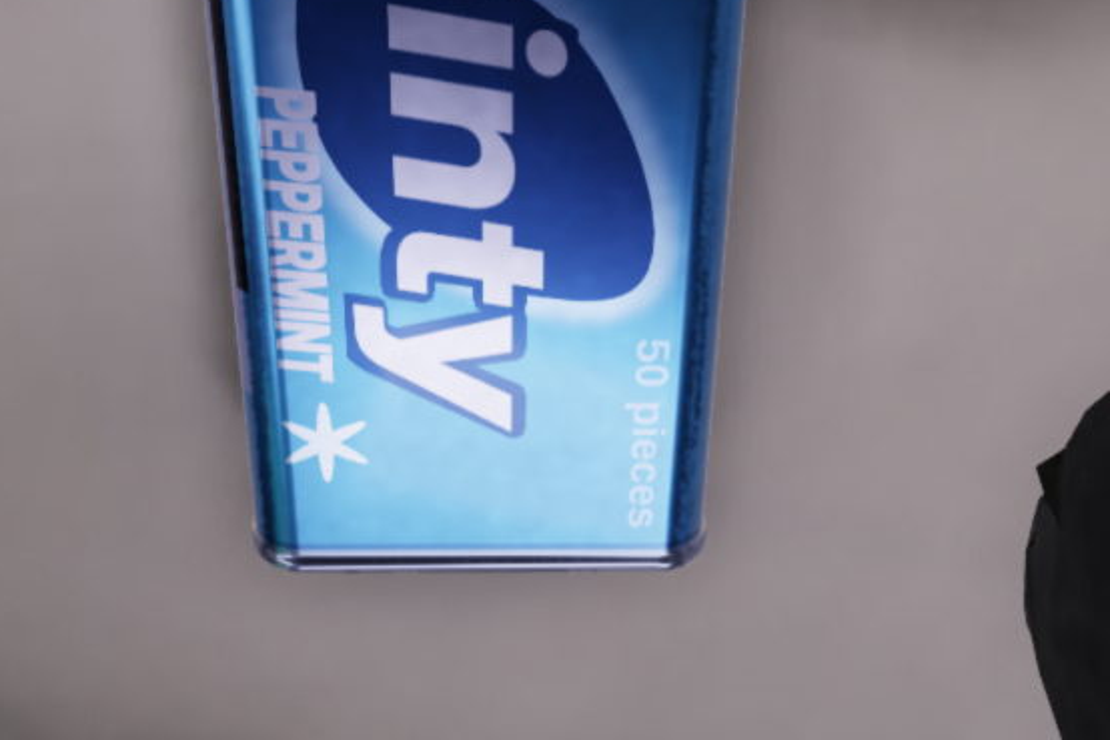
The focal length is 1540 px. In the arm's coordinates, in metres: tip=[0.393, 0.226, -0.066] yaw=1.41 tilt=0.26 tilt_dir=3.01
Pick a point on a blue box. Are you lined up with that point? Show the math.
Blue box: at (473, 5)
Going straight down, the gripper lands at: (484, 316)
Offset right in the picture ≈ -0.001 m
Offset up in the picture ≈ 0.025 m
Picture right, in the arm's axes = (cos(yaw), sin(yaw)) = (cos(1.41), sin(1.41)) = (0.160, 0.987)
Picture up, in the arm's axes = (-sin(yaw), cos(yaw)) = (-0.987, 0.160)
Move = offset right * picture right + offset up * picture up = -0.001 * (0.160, 0.987) + 0.025 * (-0.987, 0.160) = (-0.025, 0.003) m
New position = tip + move = (0.393, 0.226) + (-0.025, 0.003) = (0.368, 0.229) m
Distance to move = sqrt((-0.025)^2 + 0.003^2) = 0.025 m
Lined up (within 0.02 m)? 0.025 >= 0.02, so no
